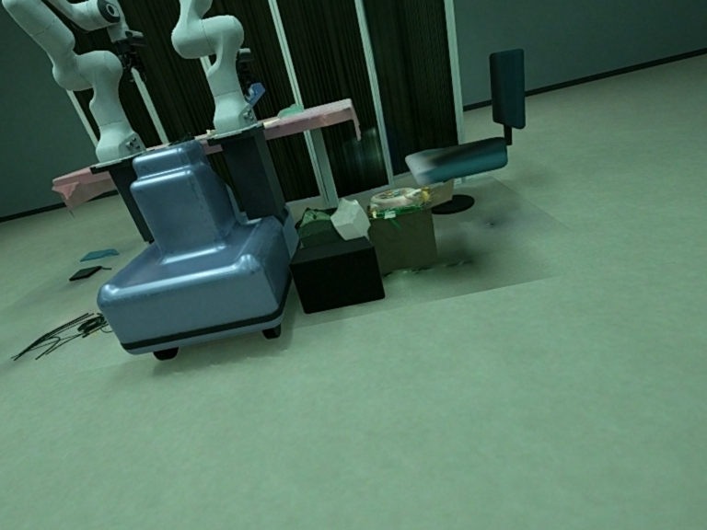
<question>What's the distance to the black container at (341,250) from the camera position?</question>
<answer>152 centimeters</answer>
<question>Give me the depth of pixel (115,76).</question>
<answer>145 centimeters</answer>
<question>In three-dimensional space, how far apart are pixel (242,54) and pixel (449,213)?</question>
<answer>137 centimeters</answer>
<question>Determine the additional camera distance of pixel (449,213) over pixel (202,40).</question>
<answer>89 centimeters</answer>
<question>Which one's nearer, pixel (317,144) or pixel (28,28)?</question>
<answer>pixel (28,28)</answer>
